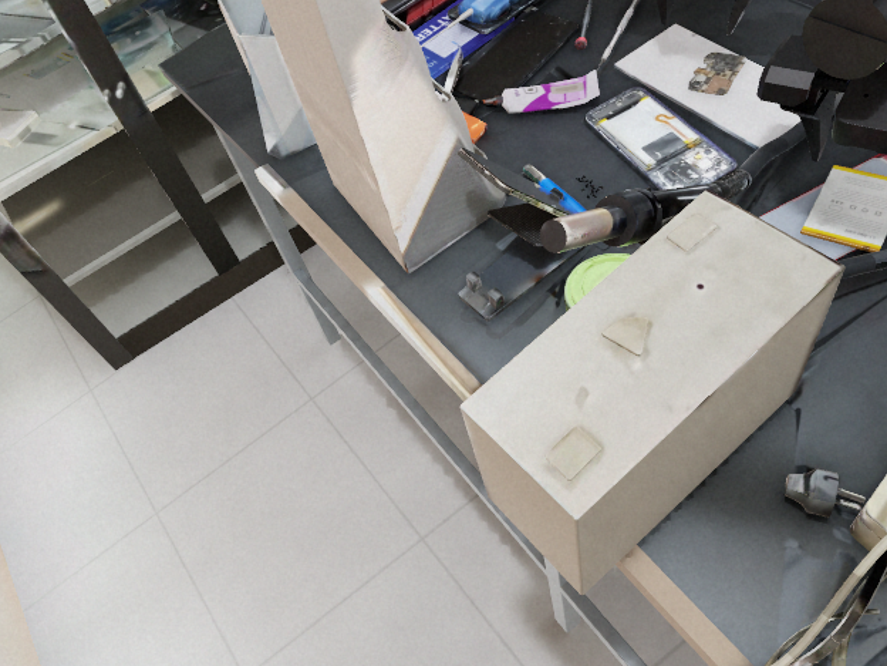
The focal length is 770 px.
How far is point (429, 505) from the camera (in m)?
1.458
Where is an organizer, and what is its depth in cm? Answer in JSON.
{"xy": [405, 185], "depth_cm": 74.0}
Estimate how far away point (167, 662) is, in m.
1.426
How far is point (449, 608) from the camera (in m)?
1.345
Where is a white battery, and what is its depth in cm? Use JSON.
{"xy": [853, 199], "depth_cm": 71.4}
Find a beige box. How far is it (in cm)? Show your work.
Pixel: (573, 411)
Endpoints: (506, 515), (795, 237)
Apparent size = √((795 - 506)² + (515 - 237)²) = 401 px
Physical size ≈ 27.9 cm
Depth = focal length × physical size / apparent size = 770 × 27.9 / 401 = 53.6 cm
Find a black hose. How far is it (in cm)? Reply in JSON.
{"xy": [754, 162], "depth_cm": 70.1}
